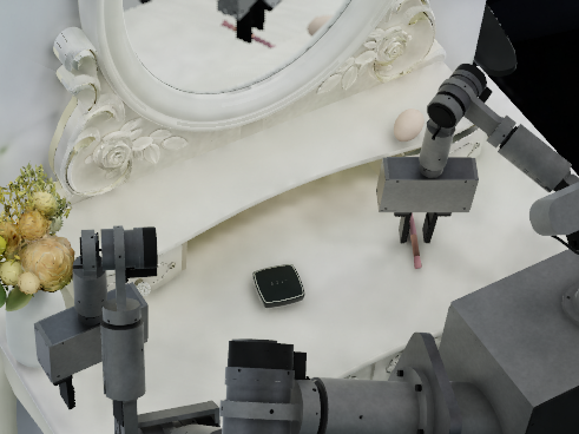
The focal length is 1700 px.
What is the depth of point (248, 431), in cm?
187.2
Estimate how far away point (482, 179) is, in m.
2.801
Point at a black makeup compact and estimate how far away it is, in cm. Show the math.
Position in the image: (267, 280)
Edges: (257, 291), (300, 280)
Size in the image = √((300 - 257)² + (291 - 280)²) = 44 px
True size ≈ 7.0 cm
Distance = focal length × true size / size in the image = 1700 × 7.0 / 44 = 270.5 cm
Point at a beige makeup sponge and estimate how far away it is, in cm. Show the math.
Position in the image: (406, 120)
Edges: (409, 108), (409, 141)
Size in the image = 141 - 108 = 33 px
True size ≈ 5.5 cm
Distance = focal length × true size / size in the image = 1700 × 5.5 / 33 = 283.3 cm
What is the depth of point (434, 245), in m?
2.707
